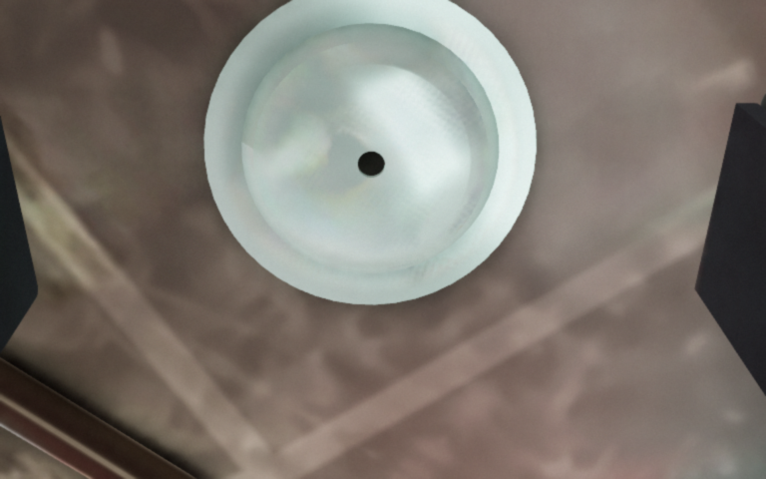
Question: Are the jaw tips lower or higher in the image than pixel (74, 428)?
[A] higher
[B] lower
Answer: A

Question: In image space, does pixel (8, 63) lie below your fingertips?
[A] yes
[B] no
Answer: B

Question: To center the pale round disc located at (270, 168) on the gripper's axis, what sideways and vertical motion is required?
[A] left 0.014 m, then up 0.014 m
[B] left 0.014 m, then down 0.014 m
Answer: B

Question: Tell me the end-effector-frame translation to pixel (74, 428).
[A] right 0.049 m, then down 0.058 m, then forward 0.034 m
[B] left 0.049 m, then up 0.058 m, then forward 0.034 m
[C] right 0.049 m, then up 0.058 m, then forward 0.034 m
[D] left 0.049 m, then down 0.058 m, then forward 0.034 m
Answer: D

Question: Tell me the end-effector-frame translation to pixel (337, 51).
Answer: Left 0.004 m, then up 0.002 m, then forward 0.043 m

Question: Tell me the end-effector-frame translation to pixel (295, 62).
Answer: Left 0.010 m, then up 0.001 m, then forward 0.044 m

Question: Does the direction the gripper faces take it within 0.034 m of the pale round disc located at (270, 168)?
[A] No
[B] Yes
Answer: B

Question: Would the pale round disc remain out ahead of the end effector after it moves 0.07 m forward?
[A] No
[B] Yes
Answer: A

